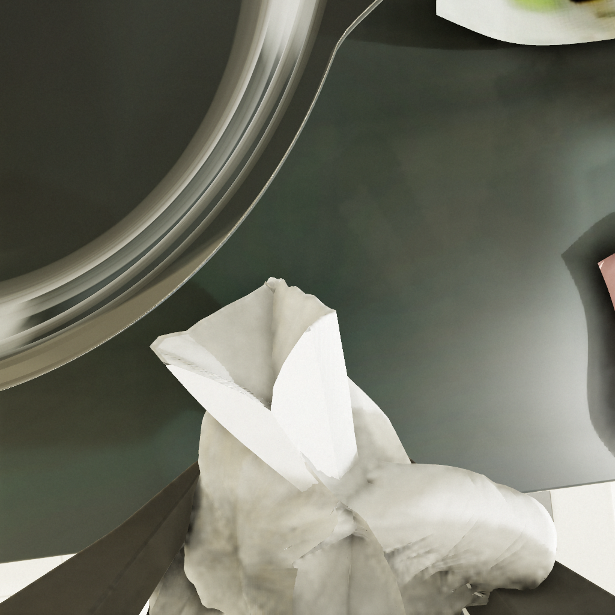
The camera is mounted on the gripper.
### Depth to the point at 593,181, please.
152 millimeters

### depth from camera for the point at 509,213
153 millimeters

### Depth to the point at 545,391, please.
158 millimeters

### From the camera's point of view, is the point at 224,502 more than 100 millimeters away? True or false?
False

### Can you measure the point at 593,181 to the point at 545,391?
77 millimeters

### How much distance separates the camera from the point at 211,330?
68 millimeters

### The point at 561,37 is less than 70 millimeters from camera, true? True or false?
False

